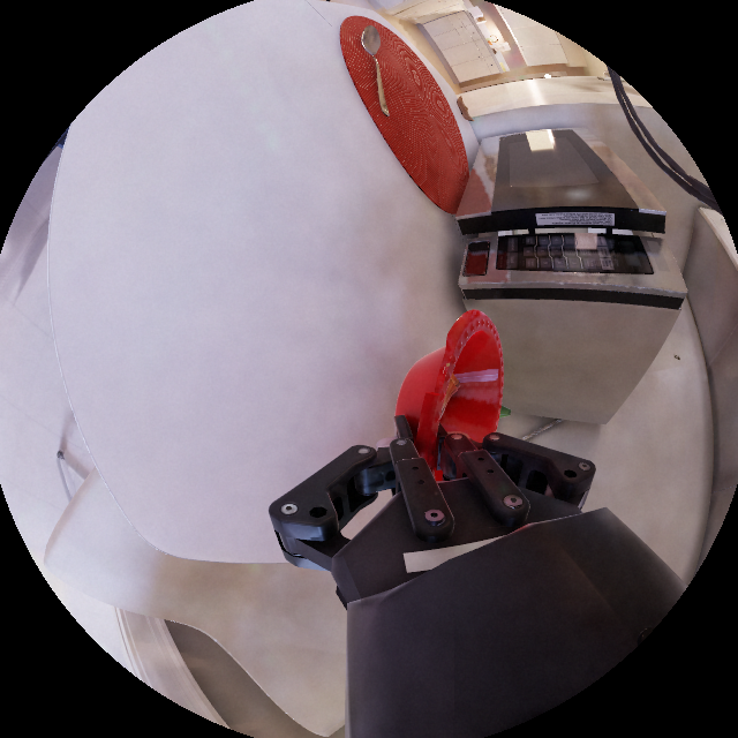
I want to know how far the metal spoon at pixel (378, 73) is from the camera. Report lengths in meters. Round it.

0.16 m

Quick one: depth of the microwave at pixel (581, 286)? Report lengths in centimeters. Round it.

20 cm

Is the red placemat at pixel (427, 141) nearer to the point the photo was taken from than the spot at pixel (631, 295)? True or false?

false

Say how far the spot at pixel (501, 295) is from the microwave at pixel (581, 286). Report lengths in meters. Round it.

0.10 m

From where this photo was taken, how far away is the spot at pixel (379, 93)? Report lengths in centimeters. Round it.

18 cm

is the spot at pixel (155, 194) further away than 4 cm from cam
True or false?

true

